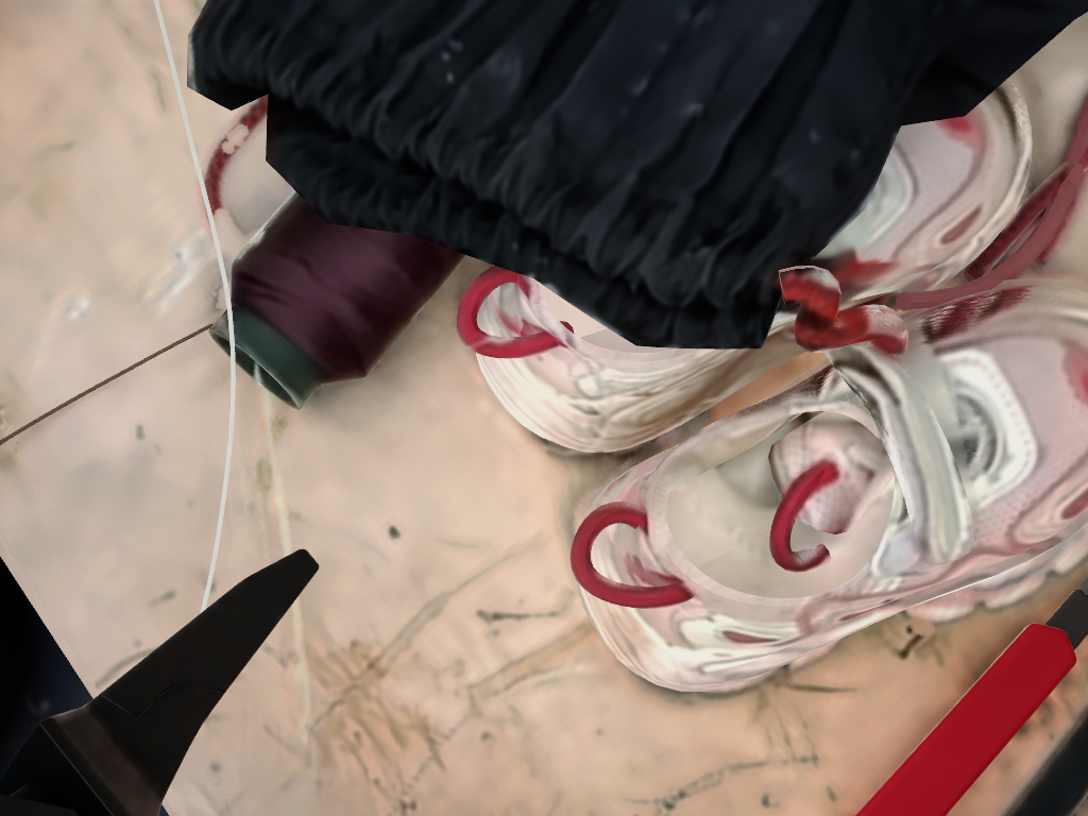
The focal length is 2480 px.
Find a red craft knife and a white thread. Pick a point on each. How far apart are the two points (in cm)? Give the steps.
Red craft knife: at (1017, 689), depth ≈ 64.2 cm
White thread: at (159, 14), depth ≈ 62.5 cm
Offset in the image plane ≈ 27.8 cm
Depth offset = 64.2 - 62.5 = 1.7 cm
Total distance = √(offset in the image plane² + depth offset²) = √(27.8² + 1.7²) = 27.9 cm
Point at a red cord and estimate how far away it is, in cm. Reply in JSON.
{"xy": [991, 278], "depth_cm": 65.9}
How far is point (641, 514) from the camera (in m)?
0.60
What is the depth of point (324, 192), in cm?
62.5
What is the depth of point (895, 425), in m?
0.60
